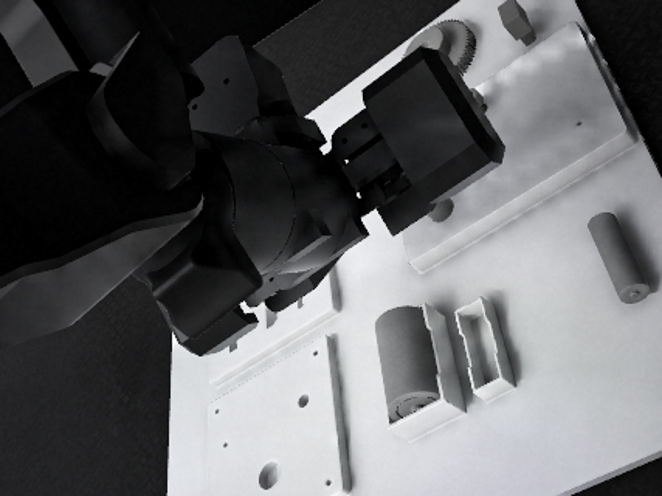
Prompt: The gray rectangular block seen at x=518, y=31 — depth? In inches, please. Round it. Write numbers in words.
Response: twenty-three inches

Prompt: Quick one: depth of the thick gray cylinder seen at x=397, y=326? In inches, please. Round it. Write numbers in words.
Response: twenty inches

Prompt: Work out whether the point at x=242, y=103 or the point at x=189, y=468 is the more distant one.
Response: the point at x=189, y=468

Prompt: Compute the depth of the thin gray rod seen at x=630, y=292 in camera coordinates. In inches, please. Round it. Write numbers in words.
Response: seventeen inches

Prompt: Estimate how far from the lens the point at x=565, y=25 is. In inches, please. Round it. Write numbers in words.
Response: twenty-two inches

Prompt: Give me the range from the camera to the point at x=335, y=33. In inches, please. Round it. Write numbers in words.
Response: thirty inches

